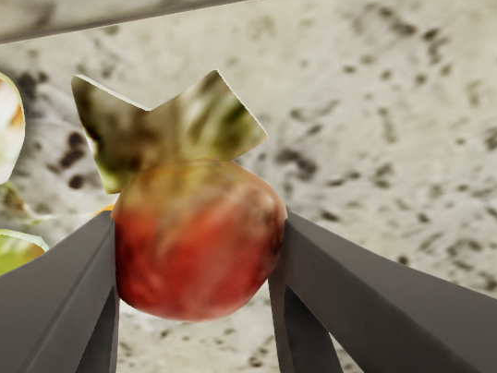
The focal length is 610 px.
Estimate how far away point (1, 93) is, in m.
0.143
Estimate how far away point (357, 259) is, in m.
0.074
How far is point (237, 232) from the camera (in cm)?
9.2
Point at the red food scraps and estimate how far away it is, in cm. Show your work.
Pixel: (172, 154)
Edge pixels: (168, 100), (217, 320)
Size in pixels = sqrt((217 - 168)^2 + (320 - 100)^2) = 225 px
True size: about 3.7 cm
Depth = focal length * true size / size in pixels = 610 * 3.7 / 225 = 10.0 cm
